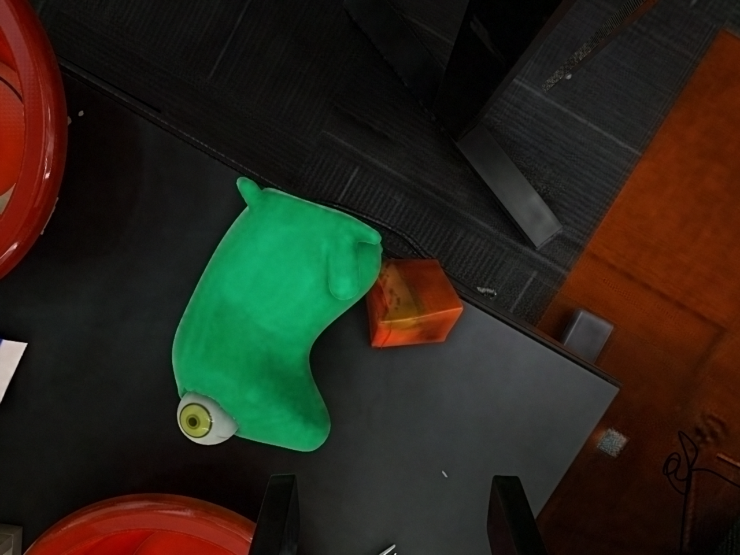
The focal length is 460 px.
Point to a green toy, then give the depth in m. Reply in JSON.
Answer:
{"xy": [273, 399], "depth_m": 0.196}

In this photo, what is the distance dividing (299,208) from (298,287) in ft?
0.107

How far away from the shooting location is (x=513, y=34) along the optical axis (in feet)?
1.452

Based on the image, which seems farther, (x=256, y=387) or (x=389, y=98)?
(x=389, y=98)

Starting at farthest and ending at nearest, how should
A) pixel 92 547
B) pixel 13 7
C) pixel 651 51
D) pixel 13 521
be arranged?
pixel 651 51, pixel 13 521, pixel 92 547, pixel 13 7

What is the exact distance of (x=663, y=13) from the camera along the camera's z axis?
0.912 metres

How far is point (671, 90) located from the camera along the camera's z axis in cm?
92.6

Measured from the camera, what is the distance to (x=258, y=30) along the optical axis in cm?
95.2

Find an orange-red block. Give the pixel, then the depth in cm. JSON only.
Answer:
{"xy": [409, 317], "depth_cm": 20.6}

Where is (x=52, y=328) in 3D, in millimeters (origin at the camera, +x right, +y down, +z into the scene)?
(-179, 29, 257)

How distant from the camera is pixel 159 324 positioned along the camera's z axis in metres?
0.255

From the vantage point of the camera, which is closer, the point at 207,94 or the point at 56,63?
the point at 56,63

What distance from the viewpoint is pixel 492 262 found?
975 mm

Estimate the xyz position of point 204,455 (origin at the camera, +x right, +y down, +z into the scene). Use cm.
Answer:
(-9.5, 10.2, 26.2)

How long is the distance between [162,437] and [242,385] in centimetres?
10.6

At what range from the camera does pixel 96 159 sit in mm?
247

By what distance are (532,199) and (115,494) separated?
832mm

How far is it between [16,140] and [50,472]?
0.619ft

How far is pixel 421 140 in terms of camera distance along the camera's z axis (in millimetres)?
958
